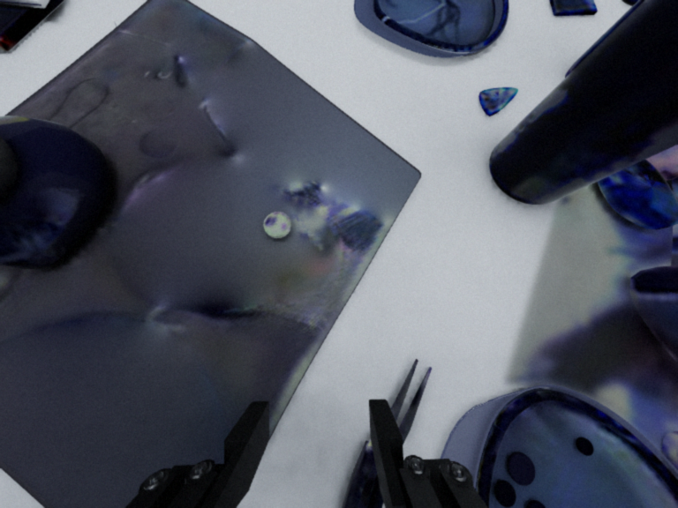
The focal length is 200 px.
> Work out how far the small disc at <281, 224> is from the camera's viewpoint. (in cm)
15.1 cm.
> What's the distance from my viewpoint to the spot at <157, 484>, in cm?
5.1 cm.
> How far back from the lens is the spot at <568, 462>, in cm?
12.3 cm.
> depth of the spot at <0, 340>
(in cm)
13.4 cm.
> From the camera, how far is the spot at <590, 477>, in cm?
12.2 cm.
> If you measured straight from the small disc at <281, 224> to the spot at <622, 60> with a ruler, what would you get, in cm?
19.3 cm.
